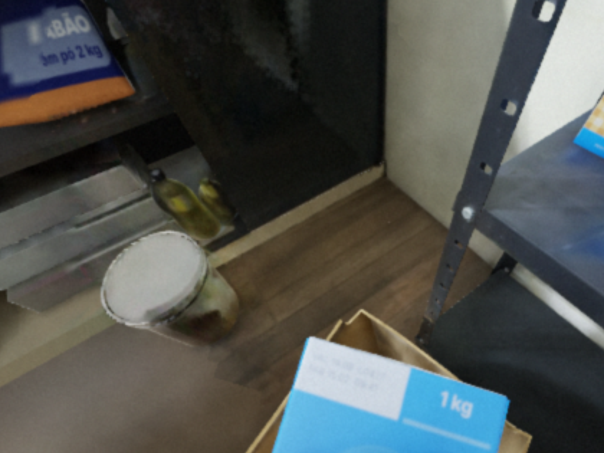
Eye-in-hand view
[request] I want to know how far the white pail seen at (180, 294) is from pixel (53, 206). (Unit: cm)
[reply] Measured point to point, the white pail seen at (180, 294) and pixel (53, 206) are 38.3 cm apart.
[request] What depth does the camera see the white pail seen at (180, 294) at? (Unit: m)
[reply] From the lens, the white pail seen at (180, 294) is about 0.585 m away.
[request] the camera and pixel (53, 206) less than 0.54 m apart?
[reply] Nope
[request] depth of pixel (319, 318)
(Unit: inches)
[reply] Measured from the camera, pixel (319, 318) is 27.3 in away.
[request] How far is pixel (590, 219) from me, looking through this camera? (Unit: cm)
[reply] Relative to the camera, pixel (590, 219) sits at a depth of 18.9 cm.
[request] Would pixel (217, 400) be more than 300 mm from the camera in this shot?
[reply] Yep
